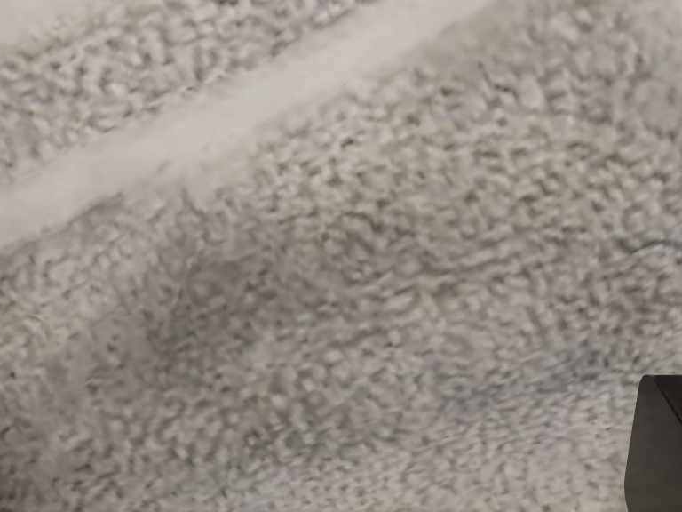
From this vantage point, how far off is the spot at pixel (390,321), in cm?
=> around 13.4cm
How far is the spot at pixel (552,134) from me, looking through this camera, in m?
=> around 0.127m
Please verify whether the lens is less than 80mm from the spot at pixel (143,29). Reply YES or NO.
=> NO
